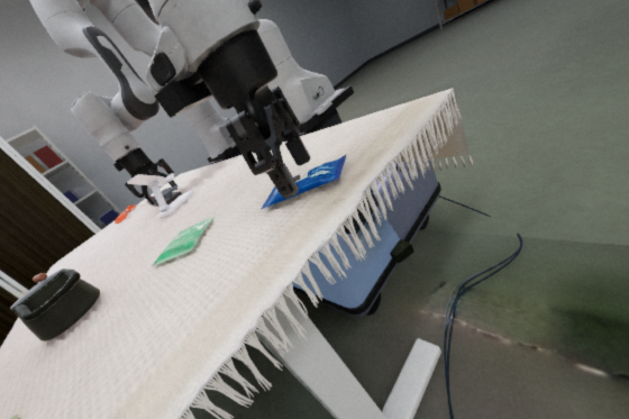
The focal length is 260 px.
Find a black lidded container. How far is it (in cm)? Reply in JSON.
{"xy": [39, 309], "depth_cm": 33.1}
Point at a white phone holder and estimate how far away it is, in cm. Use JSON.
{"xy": [169, 209], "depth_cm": 68.3}
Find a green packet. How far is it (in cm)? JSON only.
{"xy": [188, 236], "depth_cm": 41.7}
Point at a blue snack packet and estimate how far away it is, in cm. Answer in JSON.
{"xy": [310, 183], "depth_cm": 31.6}
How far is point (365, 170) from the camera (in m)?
0.30
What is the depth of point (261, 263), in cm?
25.3
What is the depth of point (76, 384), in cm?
25.1
